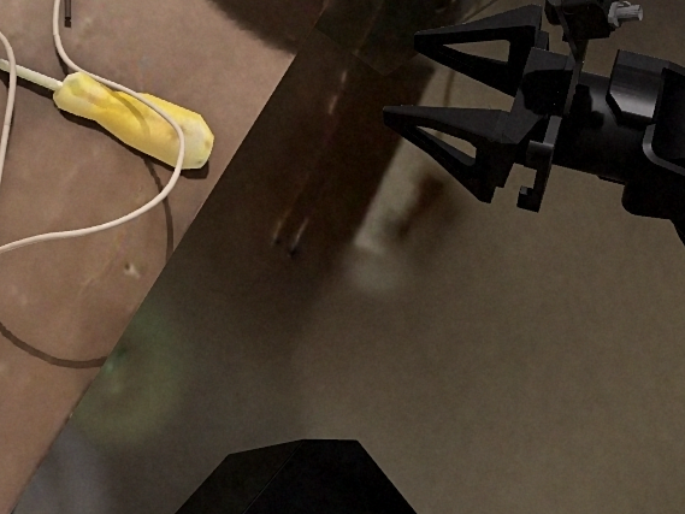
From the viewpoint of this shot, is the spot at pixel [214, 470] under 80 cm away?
No
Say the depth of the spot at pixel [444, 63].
I'd estimate 53.2 cm.
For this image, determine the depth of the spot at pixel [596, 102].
Somewhere near 46.0 cm.
